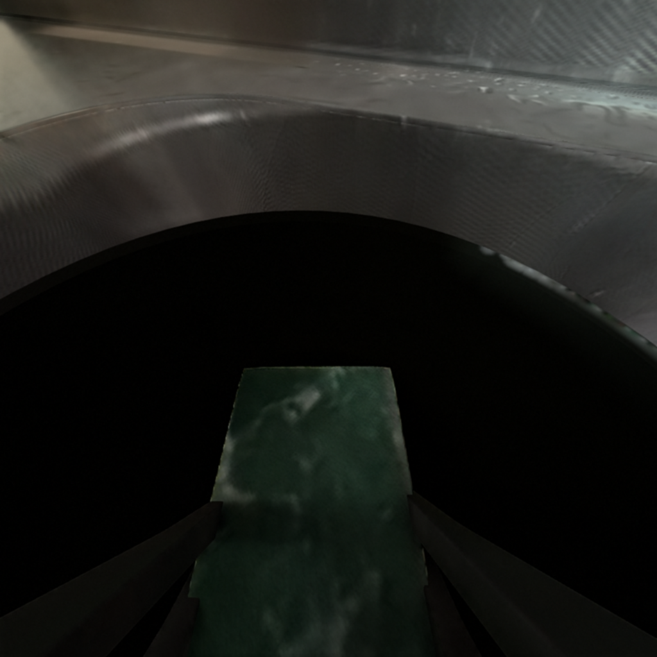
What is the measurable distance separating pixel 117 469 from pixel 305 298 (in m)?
0.117

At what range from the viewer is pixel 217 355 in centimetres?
11.4

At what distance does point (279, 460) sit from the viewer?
8.0 cm

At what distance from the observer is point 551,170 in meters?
0.105

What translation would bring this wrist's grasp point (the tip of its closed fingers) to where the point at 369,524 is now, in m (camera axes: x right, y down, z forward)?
(0.019, -0.006, -0.018)

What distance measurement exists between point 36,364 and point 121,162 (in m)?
0.135

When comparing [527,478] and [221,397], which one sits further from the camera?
[221,397]

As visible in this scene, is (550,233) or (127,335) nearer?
(127,335)

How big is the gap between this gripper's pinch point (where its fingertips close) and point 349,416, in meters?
0.038

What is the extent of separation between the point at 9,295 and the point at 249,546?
0.104 m

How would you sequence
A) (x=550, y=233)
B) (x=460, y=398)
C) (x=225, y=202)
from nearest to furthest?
(x=460, y=398) < (x=550, y=233) < (x=225, y=202)

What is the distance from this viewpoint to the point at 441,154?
113 millimetres

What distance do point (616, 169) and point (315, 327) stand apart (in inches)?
6.55

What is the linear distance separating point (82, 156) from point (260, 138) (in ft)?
0.333

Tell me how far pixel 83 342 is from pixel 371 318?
0.383 feet

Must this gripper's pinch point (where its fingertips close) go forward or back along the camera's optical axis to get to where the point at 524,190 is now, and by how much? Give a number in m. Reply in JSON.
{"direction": "forward", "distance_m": 0.026}

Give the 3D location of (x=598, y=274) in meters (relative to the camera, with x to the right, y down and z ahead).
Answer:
(0.170, -0.034, 0.128)

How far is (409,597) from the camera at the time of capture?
61 mm

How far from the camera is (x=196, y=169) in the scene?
0.146m

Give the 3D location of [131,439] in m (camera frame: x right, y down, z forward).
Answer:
(-0.093, 0.053, 0.097)

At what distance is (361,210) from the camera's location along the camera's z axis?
15.2 centimetres

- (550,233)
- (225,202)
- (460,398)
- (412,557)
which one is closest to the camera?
(412,557)

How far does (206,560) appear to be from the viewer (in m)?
0.066

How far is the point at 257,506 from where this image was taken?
7.3cm

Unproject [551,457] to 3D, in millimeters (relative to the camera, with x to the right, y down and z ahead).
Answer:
(79, 46, 72)

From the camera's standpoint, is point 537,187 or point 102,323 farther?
point 537,187

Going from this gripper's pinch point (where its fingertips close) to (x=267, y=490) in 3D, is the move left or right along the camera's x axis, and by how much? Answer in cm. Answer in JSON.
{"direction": "left", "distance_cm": 1.8}
